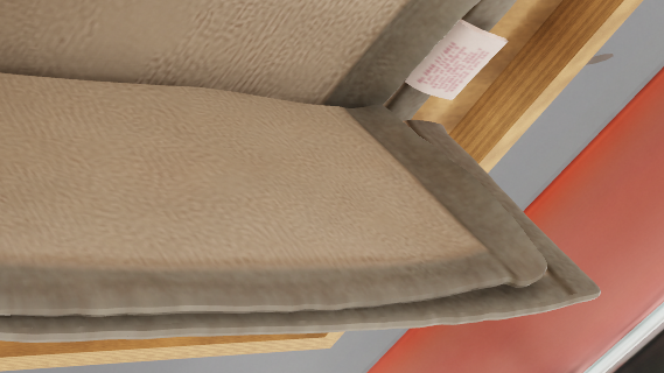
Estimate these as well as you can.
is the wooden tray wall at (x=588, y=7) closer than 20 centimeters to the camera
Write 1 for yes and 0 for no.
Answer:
0
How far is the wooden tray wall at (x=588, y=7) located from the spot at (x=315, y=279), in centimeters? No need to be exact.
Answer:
16
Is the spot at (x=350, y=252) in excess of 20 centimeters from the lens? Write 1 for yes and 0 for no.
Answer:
1
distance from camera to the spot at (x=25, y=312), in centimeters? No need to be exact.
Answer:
24
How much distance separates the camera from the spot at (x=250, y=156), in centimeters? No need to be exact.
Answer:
32
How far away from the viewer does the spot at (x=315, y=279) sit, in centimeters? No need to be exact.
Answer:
29
